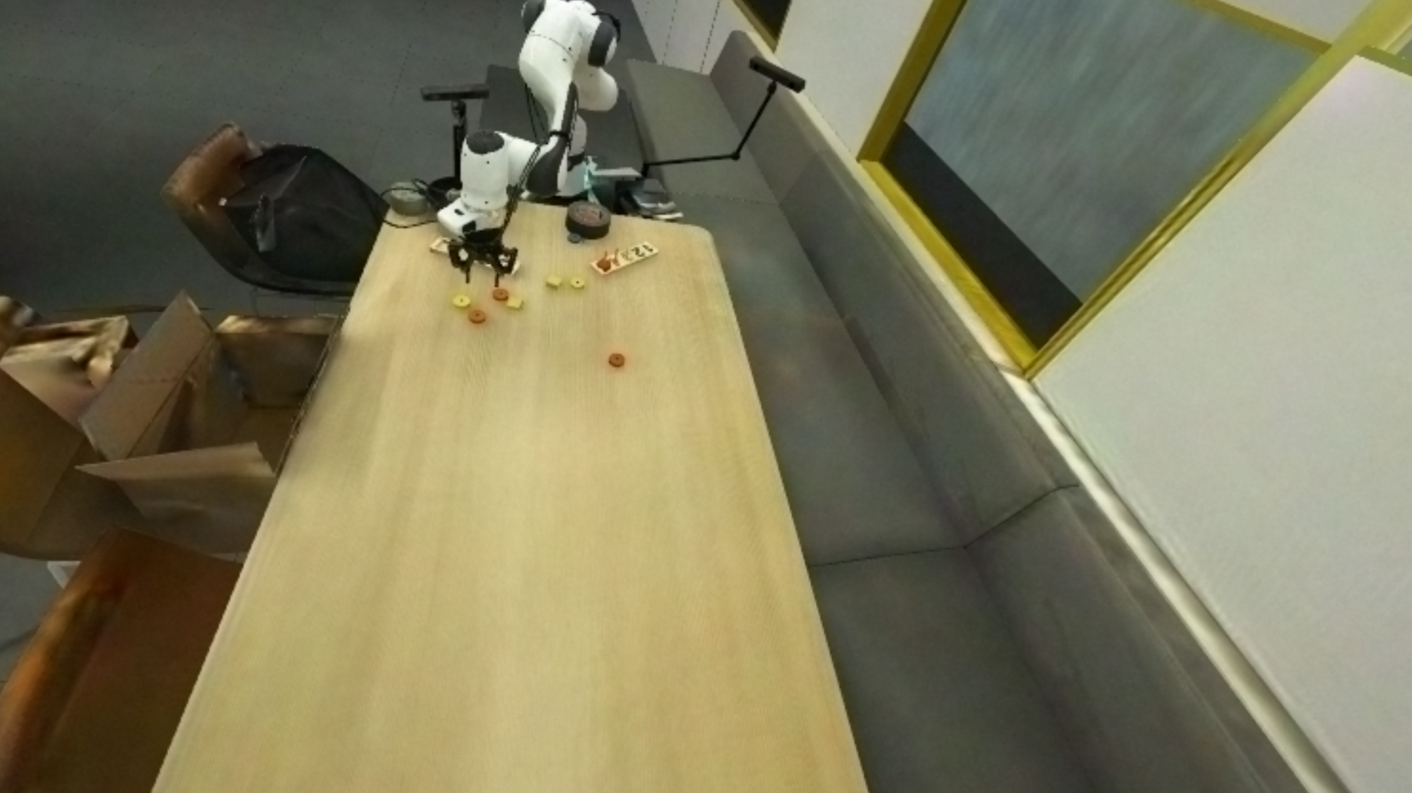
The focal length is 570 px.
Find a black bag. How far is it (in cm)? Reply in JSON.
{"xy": [278, 215], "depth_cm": 146.1}
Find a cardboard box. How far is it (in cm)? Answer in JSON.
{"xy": [206, 438], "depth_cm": 110.9}
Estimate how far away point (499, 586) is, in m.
0.915
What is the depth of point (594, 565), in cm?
98.0
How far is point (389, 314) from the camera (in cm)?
124.5
